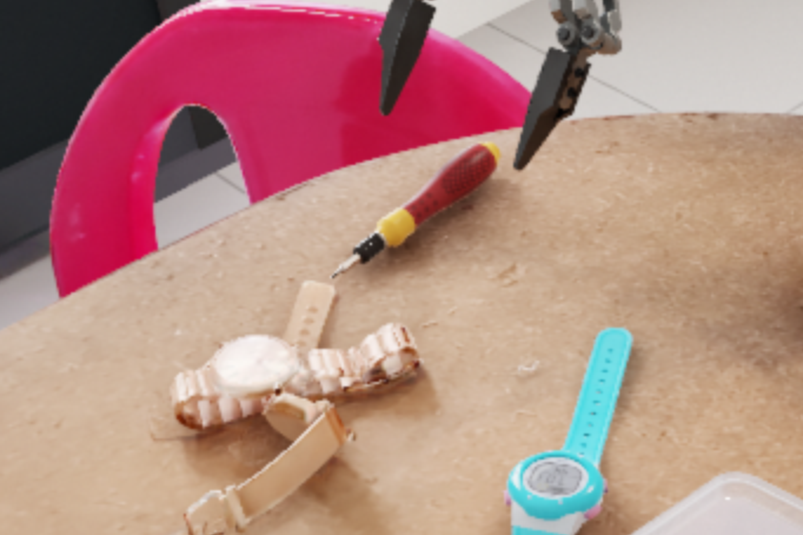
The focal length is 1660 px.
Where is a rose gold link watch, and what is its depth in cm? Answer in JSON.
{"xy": [255, 373], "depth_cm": 73.3}
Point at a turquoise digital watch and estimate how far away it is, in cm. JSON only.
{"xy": [533, 491], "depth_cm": 66.8}
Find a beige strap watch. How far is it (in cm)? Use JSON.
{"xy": [248, 500], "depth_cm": 68.6}
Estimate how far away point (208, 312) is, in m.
0.805
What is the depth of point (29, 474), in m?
0.731
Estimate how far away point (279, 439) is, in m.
0.737
